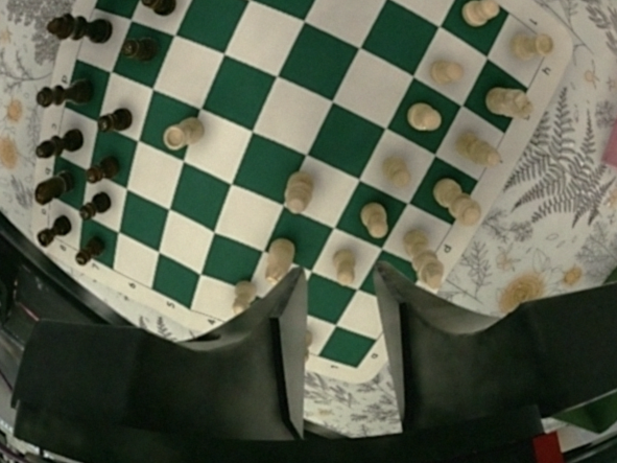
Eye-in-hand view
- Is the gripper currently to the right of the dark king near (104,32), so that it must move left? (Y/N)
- Y
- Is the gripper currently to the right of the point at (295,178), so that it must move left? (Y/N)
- Y
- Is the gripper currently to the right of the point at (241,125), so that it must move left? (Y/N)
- Y
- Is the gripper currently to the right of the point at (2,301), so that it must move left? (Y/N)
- Y
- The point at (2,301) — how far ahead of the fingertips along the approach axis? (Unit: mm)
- 29 millimetres
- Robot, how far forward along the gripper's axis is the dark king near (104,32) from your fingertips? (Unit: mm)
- 128 millimetres
